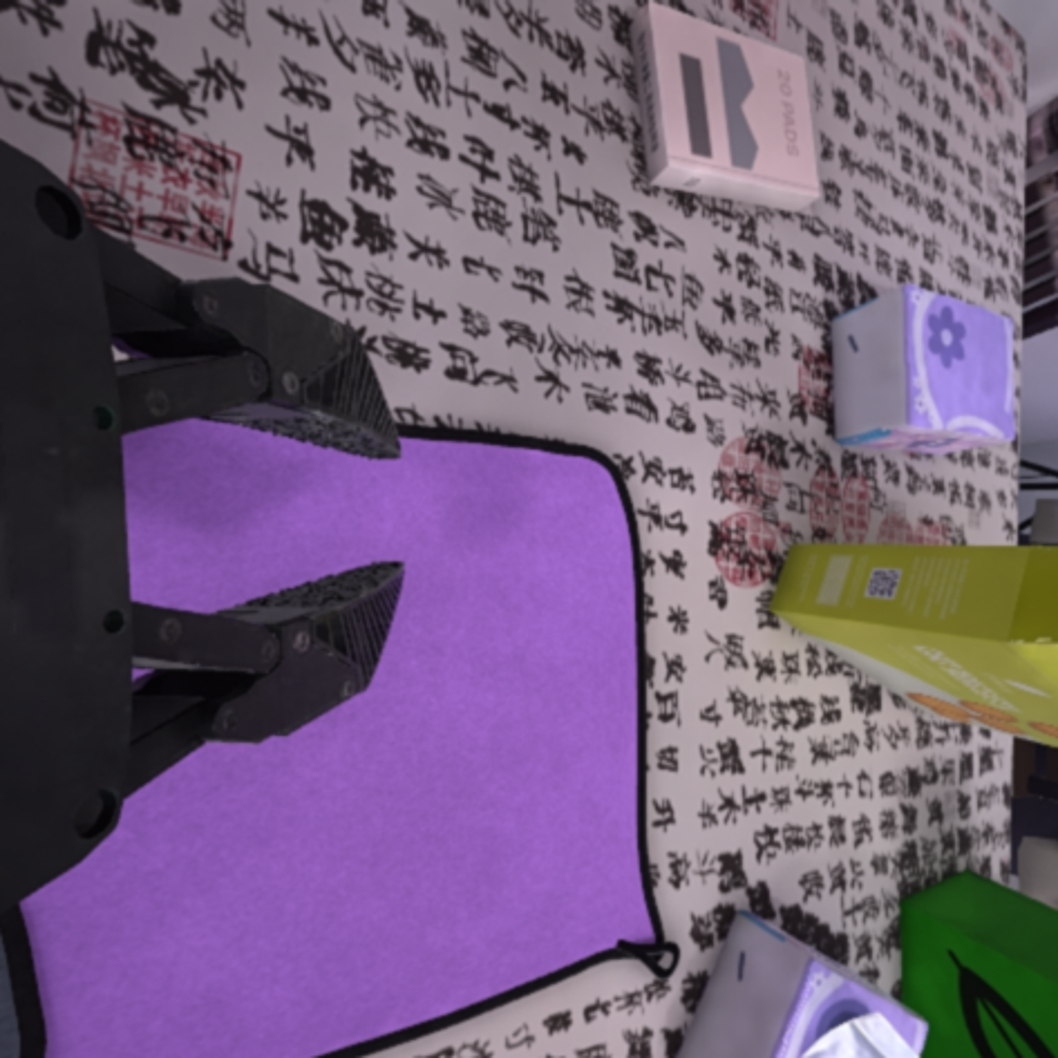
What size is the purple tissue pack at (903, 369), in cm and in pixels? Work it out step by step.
Real span ≈ 13.6 cm
Endpoints: (832, 371), (1012, 367)
Apparent span = sqrt((1012 - 832)^2 + (371 - 367)^2) = 180 px
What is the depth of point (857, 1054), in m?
0.303
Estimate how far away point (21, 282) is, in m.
0.062
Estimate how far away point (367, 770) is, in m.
0.264
